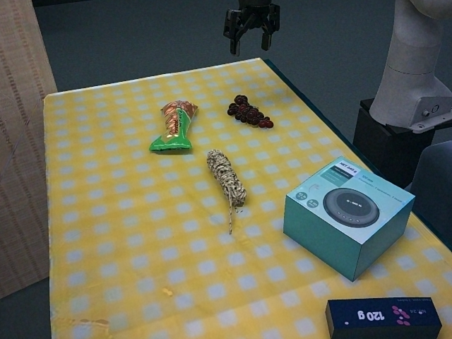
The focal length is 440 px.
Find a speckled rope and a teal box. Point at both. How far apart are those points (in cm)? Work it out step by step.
Speckled rope: at (219, 170), depth ≈ 92.8 cm
Teal box: at (362, 227), depth ≈ 71.2 cm
Difference across the image ≈ 25.2 cm
Depth difference = 92.8 - 71.2 = 21.6 cm
Straight-line distance = √(difference across the image² + depth difference²) = √(25.2² + 21.6²) = 33.2 cm
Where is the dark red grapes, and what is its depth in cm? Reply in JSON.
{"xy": [248, 114], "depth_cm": 110.4}
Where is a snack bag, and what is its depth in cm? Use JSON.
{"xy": [176, 131], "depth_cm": 105.6}
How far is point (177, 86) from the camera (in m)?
1.307
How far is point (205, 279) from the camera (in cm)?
75.6
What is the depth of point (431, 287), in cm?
73.1
